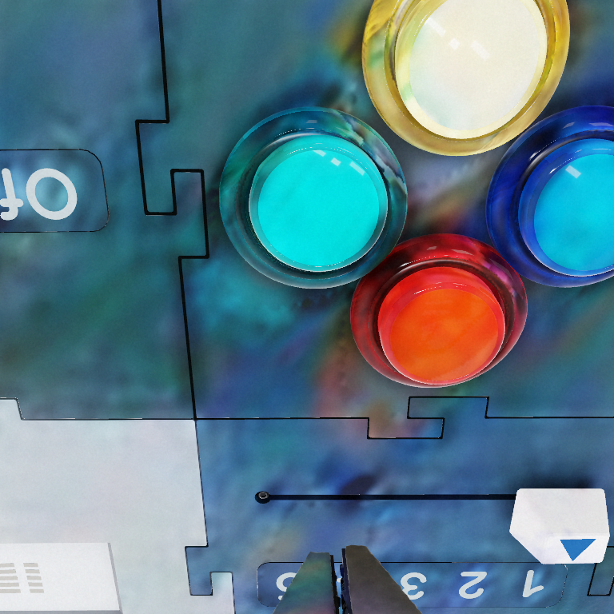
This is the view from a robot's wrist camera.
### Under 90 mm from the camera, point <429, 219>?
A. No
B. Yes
A. No

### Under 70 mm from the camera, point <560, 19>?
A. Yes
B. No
B. No

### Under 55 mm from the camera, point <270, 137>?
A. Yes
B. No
B. No

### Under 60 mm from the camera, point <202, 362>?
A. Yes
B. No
B. No

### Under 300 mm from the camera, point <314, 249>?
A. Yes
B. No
A. Yes

